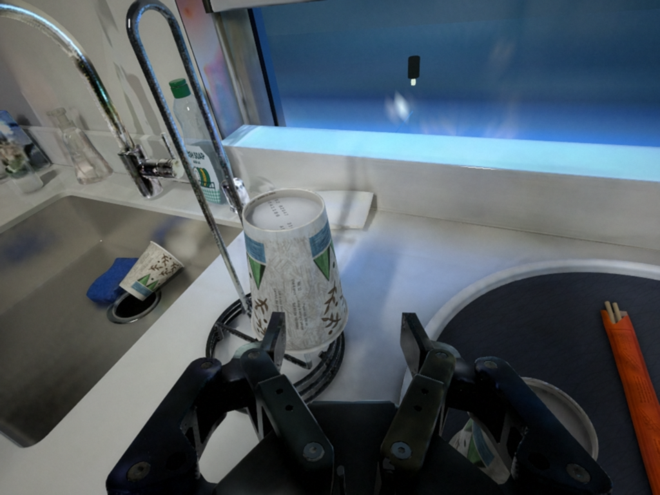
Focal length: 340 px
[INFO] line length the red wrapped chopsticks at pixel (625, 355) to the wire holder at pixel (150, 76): 46.6 centimetres
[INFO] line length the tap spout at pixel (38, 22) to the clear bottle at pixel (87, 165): 36.9 centimetres
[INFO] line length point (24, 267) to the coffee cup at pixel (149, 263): 32.3 centimetres
